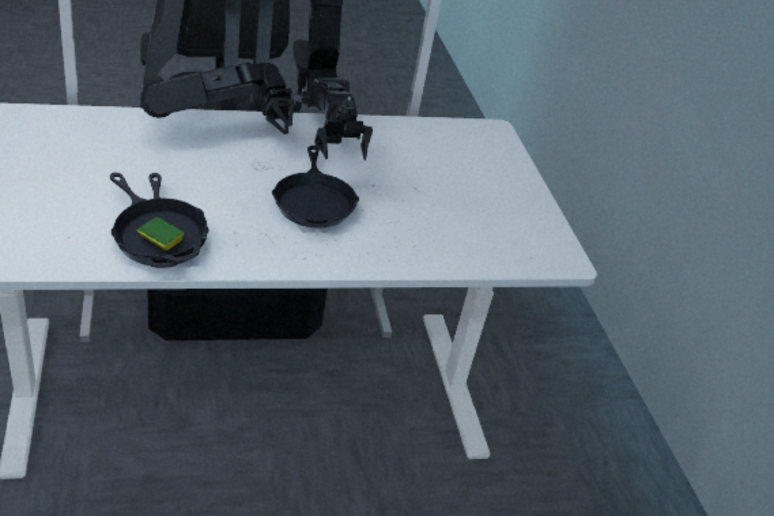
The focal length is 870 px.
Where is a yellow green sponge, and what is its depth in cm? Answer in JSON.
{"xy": [161, 236], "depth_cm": 207.4}
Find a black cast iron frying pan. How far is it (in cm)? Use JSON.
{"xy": [321, 194], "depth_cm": 235.9}
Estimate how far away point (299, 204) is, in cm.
230.8
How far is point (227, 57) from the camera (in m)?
2.612
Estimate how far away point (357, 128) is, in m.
2.278
